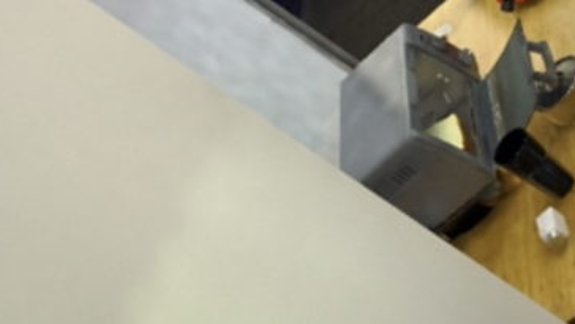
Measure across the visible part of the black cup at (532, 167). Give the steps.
Actual size ≈ 14.3 cm
Endpoints: (502, 138), (563, 196)
Apparent size = √((563 − 502)² + (196 − 138)²) = 84 px
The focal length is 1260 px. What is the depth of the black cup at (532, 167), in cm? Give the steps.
Distance from the camera = focal length × actual size ÷ apparent size = 1260 × 14.3 ÷ 84 = 214.5 cm
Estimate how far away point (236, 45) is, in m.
2.664
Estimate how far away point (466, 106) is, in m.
2.468
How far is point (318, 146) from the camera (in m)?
2.606
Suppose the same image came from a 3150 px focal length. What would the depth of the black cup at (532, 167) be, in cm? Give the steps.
Distance from the camera = focal length × actual size ÷ apparent size = 3150 × 14.3 ÷ 84 = 536.2 cm
